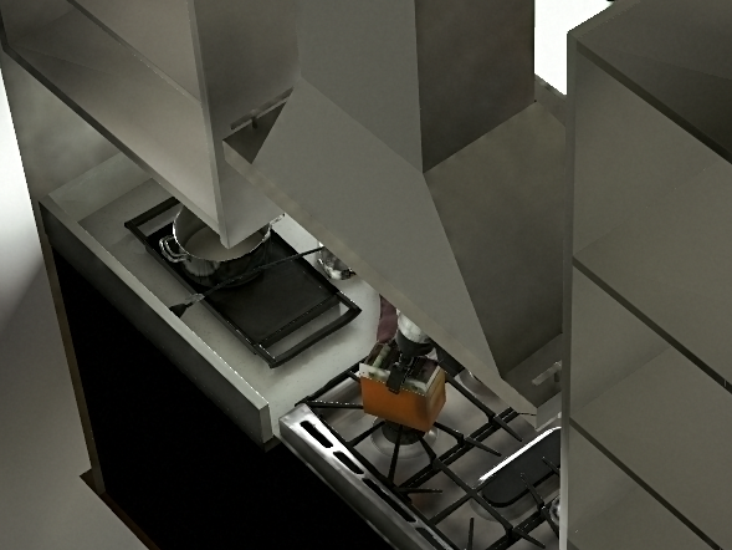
Measured in 3D, the distance from the orange box at 377,397 to the black tray at 255,316 is 39 centimetres.
Of point 362,186 and the orange box at 377,397, nearest the camera position is point 362,186.
Of point 554,310 and point 224,439, the camera is closer to point 554,310.
Along the camera's viewing axis, the black tray at 255,316 is 457 centimetres out.
The distance from the camera to point 285,548 comes out to 467 centimetres.
